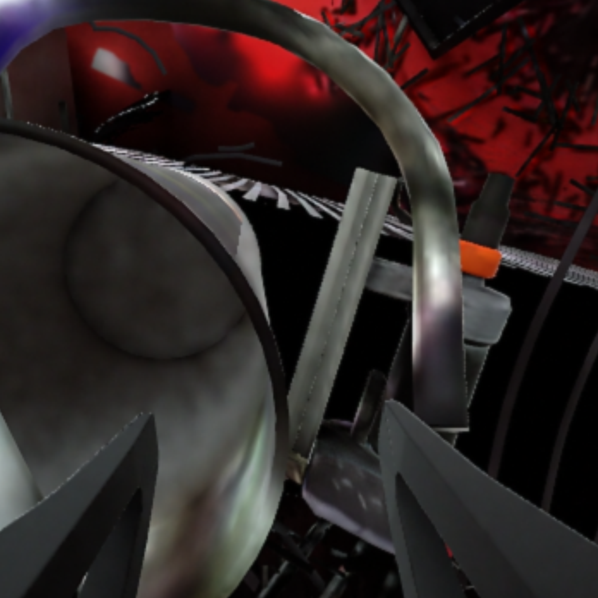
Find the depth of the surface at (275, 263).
30.1 cm
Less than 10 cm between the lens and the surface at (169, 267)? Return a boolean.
false
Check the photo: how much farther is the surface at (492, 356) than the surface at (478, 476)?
24.7 cm
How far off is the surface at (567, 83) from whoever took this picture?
76.4 cm
